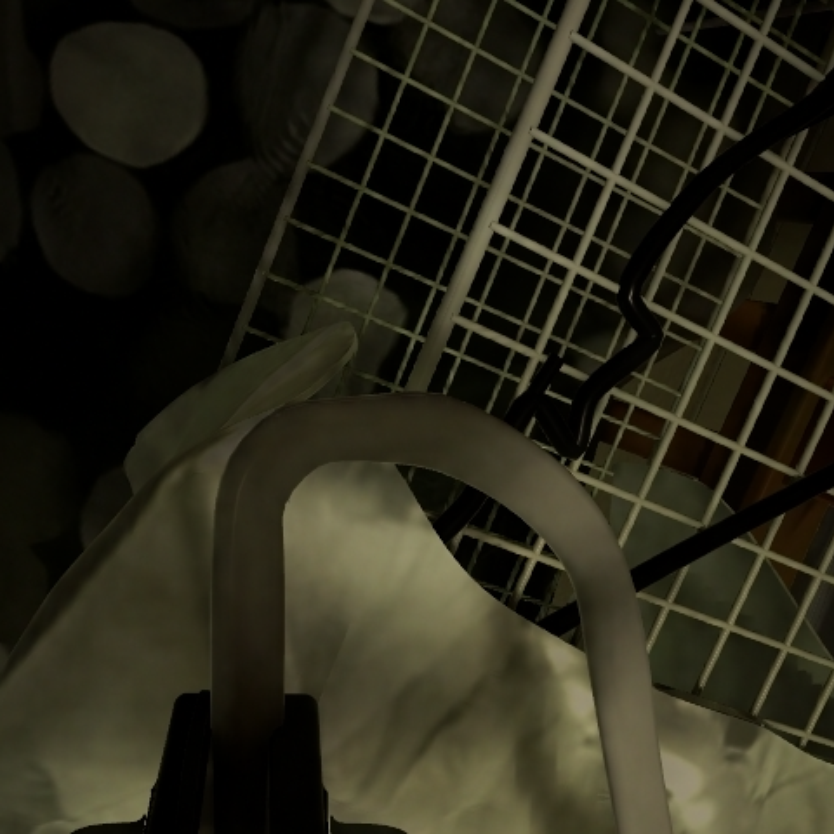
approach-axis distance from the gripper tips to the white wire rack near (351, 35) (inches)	13.0
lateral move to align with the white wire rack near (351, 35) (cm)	right: 3.6
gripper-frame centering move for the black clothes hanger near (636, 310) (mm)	right: 106, then up: 47
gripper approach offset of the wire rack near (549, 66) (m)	0.140
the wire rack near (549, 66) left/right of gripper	right
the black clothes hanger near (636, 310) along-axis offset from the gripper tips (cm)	14.1
